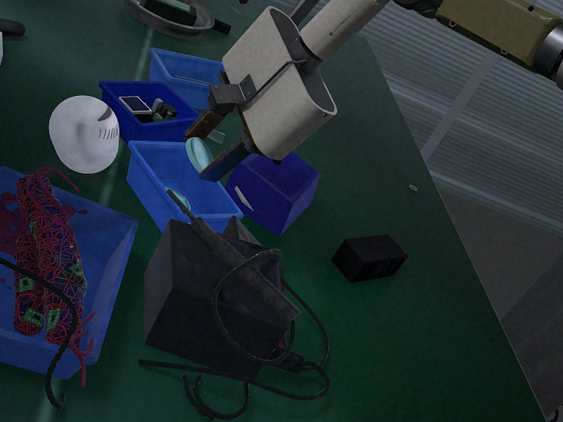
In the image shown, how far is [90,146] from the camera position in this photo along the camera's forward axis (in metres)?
0.77

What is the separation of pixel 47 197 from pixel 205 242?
0.516ft

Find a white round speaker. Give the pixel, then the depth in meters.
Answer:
(77, 135), 0.758 meters

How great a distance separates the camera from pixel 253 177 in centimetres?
87.6

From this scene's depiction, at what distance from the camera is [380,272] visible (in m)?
0.92

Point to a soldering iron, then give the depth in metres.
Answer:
[276, 306], 0.631 metres

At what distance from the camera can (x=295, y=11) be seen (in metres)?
0.92

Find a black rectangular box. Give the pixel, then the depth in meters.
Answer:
[381, 258], 0.893 meters

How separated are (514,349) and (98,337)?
721 millimetres

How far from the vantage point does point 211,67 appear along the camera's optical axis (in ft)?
3.73

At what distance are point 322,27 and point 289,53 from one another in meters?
0.05

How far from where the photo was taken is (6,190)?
26.70 inches

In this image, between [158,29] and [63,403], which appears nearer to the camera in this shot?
[63,403]

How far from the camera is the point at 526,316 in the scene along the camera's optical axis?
104.5 centimetres

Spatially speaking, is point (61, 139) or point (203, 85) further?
point (203, 85)

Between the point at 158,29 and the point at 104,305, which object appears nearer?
the point at 104,305

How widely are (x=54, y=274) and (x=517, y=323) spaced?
0.75 m

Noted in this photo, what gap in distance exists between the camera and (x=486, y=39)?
1.981ft

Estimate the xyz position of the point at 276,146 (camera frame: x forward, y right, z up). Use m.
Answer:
(0.704, -0.005, 0.068)

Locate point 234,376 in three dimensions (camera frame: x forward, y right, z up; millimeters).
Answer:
(622, -43, -152)
